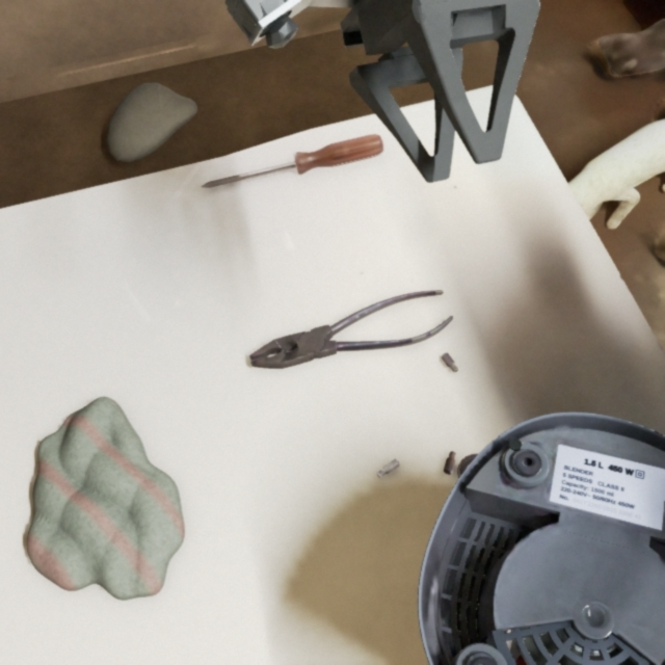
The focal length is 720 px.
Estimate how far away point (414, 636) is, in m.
0.500
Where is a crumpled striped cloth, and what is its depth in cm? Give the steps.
Position in the image: (121, 522)
Endpoints: (99, 584), (122, 408)
Span in pixels = √((122 − 99)² + (584 − 408)²) = 177 px
Physical span ≈ 14.1 cm
Distance = focal length × physical span ÷ span in pixels = 720 × 14.1 ÷ 177 = 57.4 cm
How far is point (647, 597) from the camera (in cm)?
35.3
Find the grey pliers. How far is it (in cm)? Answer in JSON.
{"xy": [300, 349], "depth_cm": 61.7}
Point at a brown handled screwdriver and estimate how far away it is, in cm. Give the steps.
Position in the image: (368, 151)
Endpoints: (201, 186), (383, 143)
Span in pixels = √((383 − 201)² + (186 − 143)²) = 187 px
Physical span ≈ 18.8 cm
Distance = focal length × physical span ÷ span in pixels = 720 × 18.8 ÷ 187 = 72.4 cm
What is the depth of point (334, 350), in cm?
61.8
